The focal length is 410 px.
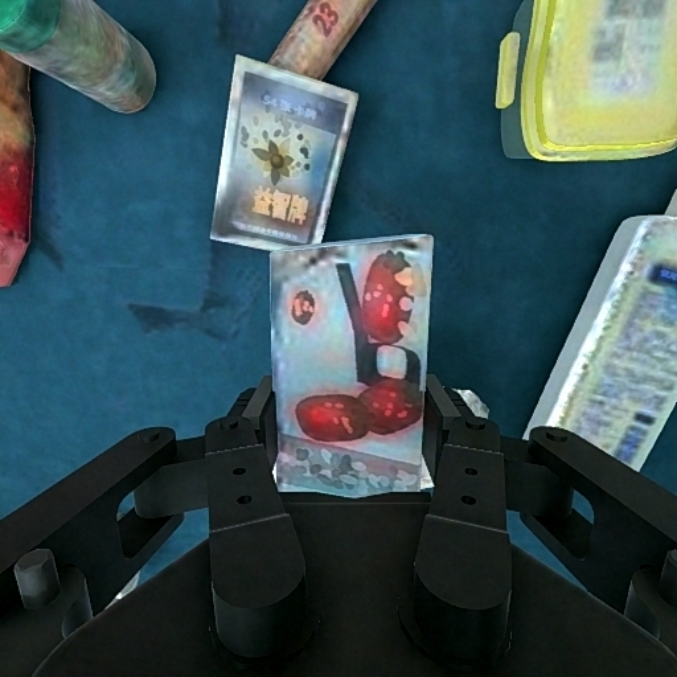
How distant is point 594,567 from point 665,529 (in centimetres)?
2.1

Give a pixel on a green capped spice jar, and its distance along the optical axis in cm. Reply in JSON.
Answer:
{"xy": [78, 46], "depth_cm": 17.1}

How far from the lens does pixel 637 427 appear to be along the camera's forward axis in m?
0.257

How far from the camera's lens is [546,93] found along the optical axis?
18.4 cm

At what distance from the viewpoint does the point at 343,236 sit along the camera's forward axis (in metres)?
0.260

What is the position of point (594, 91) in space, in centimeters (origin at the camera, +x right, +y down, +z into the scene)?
(11.4, -11.0, 18.4)

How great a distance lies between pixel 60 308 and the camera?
10.71 inches

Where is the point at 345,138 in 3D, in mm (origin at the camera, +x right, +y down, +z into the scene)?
(4, -103, 213)

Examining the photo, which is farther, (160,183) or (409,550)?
(160,183)

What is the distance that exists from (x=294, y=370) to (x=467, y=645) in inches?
3.56

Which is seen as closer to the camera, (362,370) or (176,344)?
(362,370)

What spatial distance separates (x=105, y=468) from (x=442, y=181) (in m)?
0.233

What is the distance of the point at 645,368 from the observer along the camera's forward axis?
0.810 ft

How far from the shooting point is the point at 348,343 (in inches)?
5.05

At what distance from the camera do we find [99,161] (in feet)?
0.815

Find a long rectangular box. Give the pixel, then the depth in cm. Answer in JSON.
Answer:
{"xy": [340, 399], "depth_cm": 13.3}

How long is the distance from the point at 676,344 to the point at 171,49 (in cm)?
33.7

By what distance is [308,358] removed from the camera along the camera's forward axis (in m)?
0.130

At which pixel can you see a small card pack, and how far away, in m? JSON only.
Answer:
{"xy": [278, 163], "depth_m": 0.214}

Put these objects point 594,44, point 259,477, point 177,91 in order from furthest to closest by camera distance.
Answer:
point 177,91 → point 594,44 → point 259,477
